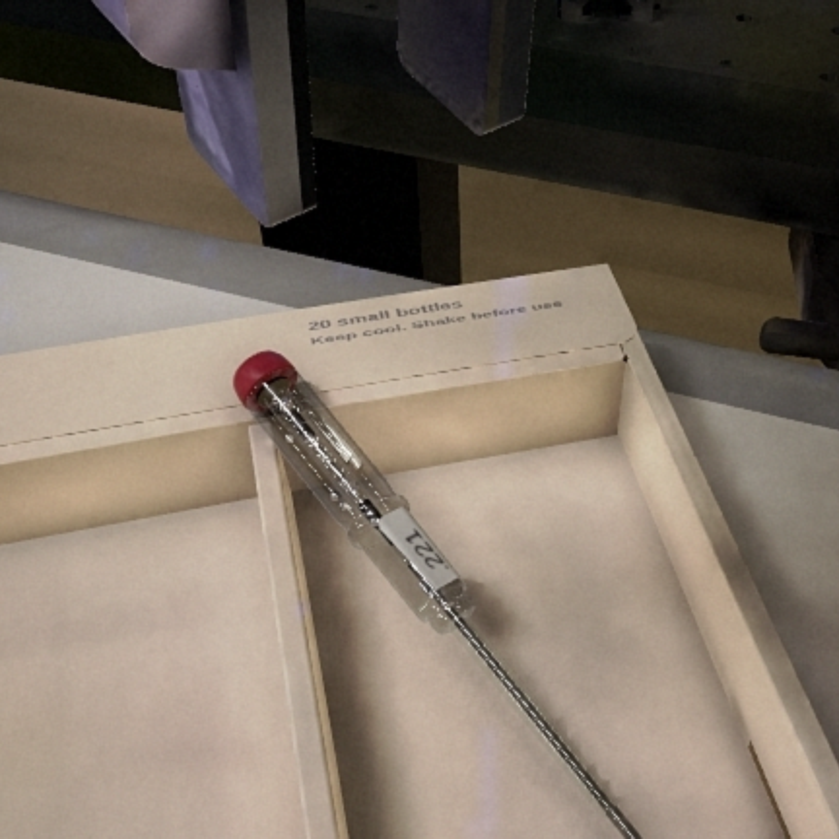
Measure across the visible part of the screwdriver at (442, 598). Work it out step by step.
True span ≈ 1.2 cm
Endpoints: (419, 619), (463, 582)
Span in pixels = √((463 − 419)² + (619 − 582)²) = 57 px
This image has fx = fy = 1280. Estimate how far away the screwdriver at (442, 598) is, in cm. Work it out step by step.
Distance = focal length × true span / span in pixels = 1280 × 1.2 / 57 = 26.9 cm
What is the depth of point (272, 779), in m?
0.263
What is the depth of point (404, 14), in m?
0.183
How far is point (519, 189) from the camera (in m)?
1.622
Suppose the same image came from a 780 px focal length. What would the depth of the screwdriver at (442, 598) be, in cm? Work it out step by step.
Distance = focal length × true span / span in pixels = 780 × 1.2 / 57 = 16.4 cm
